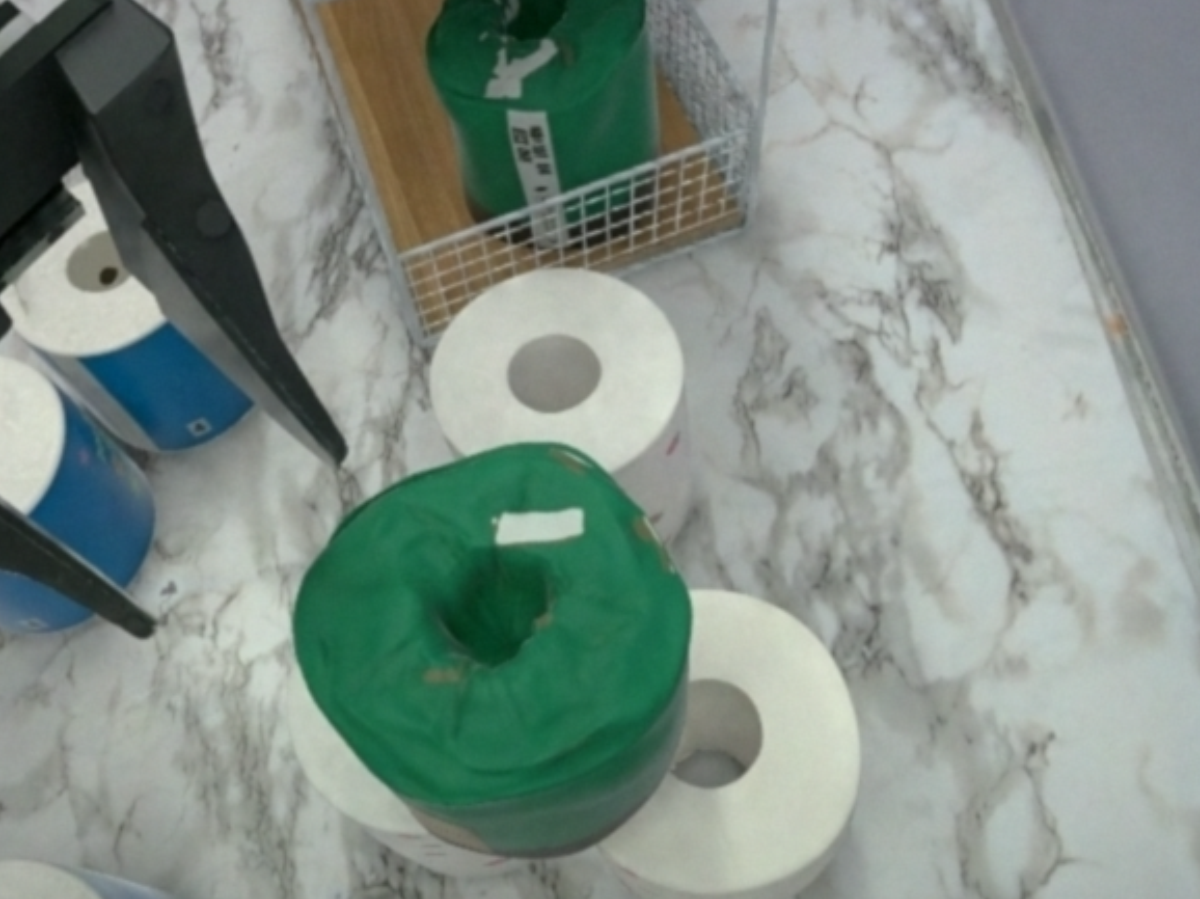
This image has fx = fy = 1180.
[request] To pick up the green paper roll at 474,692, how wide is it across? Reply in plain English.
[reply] The green paper roll at 474,692: about 109 mm.
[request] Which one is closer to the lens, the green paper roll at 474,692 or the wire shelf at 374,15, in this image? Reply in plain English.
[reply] the green paper roll
